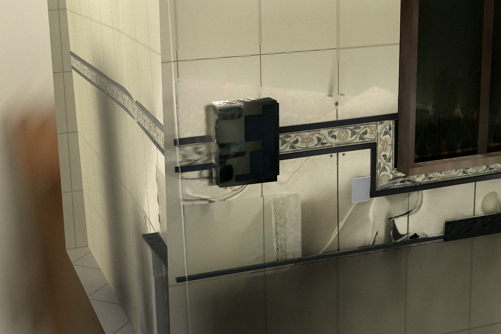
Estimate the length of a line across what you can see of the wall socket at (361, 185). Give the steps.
Actual span: about 10.4 cm
Endpoints: (361, 177), (361, 200)
Span in the image = 200 - 177 = 23 px
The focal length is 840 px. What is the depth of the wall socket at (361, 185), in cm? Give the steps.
Depth = focal length * actual span / span in the image = 840 * 10.4 / 23 = 379.8 cm
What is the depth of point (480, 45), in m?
3.629
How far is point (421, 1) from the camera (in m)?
3.491
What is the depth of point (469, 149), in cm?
371.3
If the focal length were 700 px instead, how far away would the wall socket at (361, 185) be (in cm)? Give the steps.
Depth = focal length * actual span / span in the image = 700 * 10.4 / 23 = 316.5 cm
